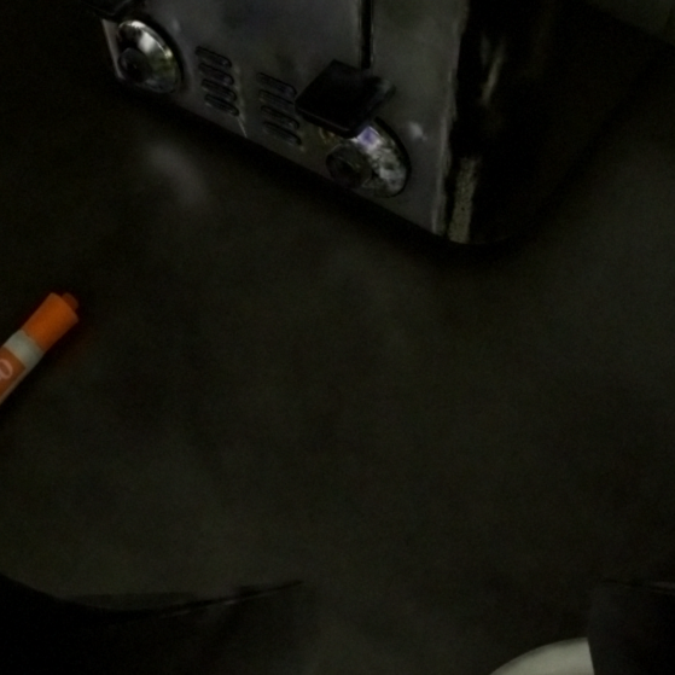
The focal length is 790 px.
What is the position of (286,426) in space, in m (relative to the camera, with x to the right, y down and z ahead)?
(-0.022, 0.038, 0.330)

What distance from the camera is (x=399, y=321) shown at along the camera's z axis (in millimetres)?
355

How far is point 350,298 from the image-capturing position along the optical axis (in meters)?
0.36

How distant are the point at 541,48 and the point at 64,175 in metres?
0.27

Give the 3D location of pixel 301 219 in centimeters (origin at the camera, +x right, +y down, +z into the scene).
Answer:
(-1.8, -5.9, 39.0)

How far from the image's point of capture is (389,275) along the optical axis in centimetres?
36.9

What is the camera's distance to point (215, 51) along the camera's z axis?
361mm

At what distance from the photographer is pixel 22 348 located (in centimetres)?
33.5

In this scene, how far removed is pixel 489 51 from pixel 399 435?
0.520ft

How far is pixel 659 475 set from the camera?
310mm

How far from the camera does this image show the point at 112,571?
0.979ft

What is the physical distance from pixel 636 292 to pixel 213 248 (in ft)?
0.68

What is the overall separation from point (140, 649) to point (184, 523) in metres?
0.27

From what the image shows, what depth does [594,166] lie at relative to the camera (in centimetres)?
40.5
